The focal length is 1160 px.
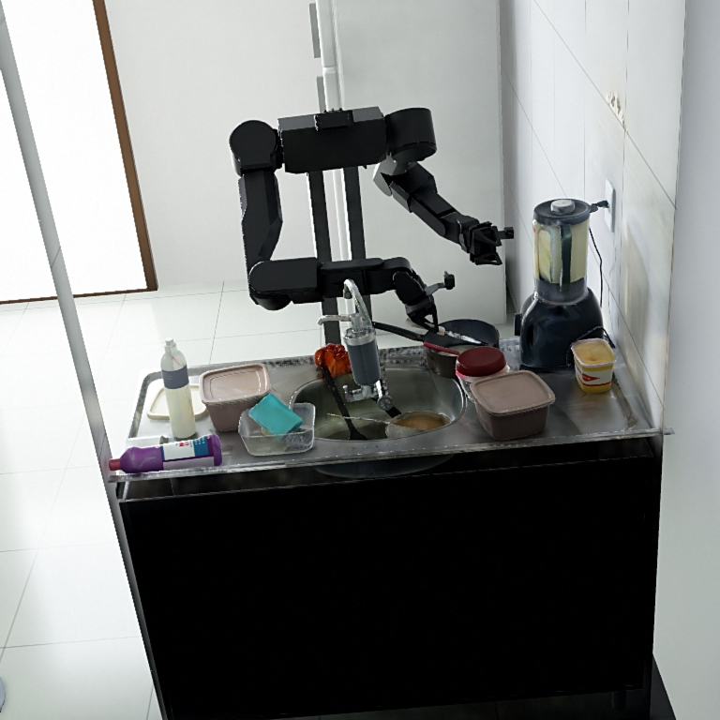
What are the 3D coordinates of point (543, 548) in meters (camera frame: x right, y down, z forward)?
(0.419, 0.432, 2.641)

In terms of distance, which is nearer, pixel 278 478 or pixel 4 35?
pixel 4 35

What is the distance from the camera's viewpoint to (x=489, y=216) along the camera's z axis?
4570mm

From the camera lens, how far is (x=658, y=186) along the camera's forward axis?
2.338 m

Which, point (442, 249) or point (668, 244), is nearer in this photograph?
point (668, 244)

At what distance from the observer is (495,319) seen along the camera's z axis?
4.793m

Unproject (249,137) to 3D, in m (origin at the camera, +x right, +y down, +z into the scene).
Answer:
(-0.272, -0.550, 2.858)

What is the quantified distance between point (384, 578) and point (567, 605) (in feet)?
1.448

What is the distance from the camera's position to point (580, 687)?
2.854 metres

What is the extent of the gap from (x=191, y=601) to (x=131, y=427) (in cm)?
43.2

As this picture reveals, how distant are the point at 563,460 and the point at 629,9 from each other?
1.196 m

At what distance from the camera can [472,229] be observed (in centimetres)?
302.4

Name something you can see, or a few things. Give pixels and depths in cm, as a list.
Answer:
- blender lid [573,217]: 266.5 cm
- detergent bottle [187,422]: 267.2 cm
- pink lid [237,382]: 273.5 cm
- blender jug [551,250]: 271.0 cm
- teal sponge [268,418]: 262.3 cm
- container [518,426]: 255.7 cm

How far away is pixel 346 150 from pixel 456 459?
864 mm

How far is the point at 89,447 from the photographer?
4.246 m

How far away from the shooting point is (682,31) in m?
2.067

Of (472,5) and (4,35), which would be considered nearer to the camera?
(4,35)

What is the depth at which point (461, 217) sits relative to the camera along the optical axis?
3.120 meters
